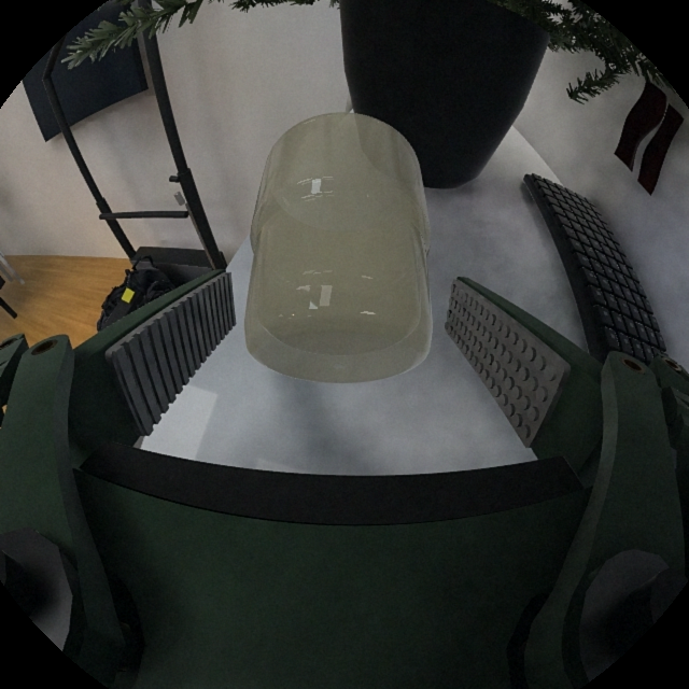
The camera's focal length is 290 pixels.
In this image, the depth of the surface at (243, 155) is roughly 909 mm.
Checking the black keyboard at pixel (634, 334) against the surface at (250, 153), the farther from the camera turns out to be the surface at (250, 153).
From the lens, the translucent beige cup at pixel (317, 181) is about 85 mm away.
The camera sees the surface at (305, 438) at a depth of 118 mm.
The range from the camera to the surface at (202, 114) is 748 mm.
